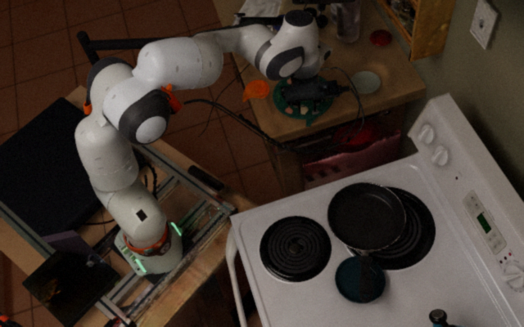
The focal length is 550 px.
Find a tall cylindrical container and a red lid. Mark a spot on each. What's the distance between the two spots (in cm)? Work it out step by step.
Tall cylindrical container: at (350, 16), depth ≈ 176.2 cm
Red lid: at (381, 37), depth ≈ 184.7 cm
Difference in the image plane ≈ 12.5 cm
Depth difference = 184.7 - 176.2 = 8.5 cm
Distance = sqrt(difference in the image plane^2 + depth difference^2) = sqrt(12.5^2 + 8.5^2) = 15.1 cm
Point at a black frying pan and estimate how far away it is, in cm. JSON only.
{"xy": [368, 227], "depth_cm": 147.0}
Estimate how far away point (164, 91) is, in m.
1.097
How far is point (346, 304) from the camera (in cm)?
137.8
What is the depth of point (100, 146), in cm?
112.3
